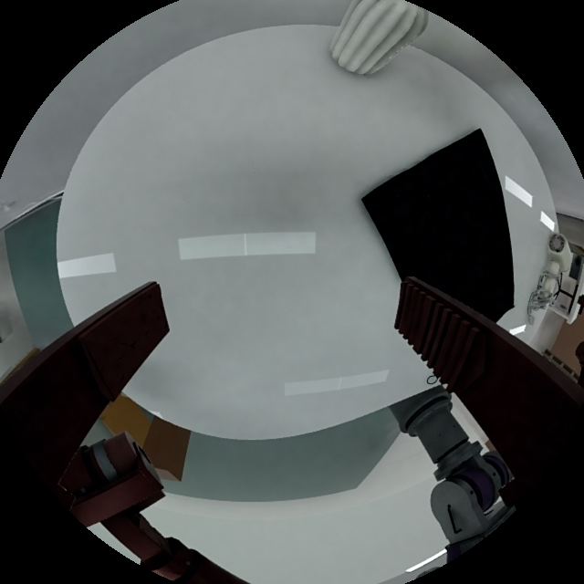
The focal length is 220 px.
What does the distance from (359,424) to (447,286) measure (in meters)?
1.804

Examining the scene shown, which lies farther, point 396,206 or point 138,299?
point 396,206

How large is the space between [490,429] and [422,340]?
1.46 inches

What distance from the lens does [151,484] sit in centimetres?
10.3

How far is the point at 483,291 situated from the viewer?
0.250 meters

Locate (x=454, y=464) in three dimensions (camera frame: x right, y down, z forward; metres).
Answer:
(0.318, 0.336, 0.236)

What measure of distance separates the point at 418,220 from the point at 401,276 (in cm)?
6.6

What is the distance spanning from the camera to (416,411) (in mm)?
390

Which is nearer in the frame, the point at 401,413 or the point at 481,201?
the point at 481,201

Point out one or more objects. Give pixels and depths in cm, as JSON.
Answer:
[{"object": "cream hair dryer", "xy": [536, 293], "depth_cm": 29.0}, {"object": "white ribbed vase", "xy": [360, 57], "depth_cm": 10.2}, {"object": "black rectangular cloth", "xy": [457, 238], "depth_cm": 20.9}]

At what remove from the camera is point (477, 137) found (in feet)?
0.510

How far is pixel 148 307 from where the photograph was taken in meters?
0.064

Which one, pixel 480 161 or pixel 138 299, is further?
pixel 480 161

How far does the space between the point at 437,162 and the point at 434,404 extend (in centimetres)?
47.7

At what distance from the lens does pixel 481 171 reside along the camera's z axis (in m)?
0.177

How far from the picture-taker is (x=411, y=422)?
387mm

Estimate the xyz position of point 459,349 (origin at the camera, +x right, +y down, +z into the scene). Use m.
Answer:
(0.044, 0.015, 0.043)

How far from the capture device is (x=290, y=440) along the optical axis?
4.992 ft
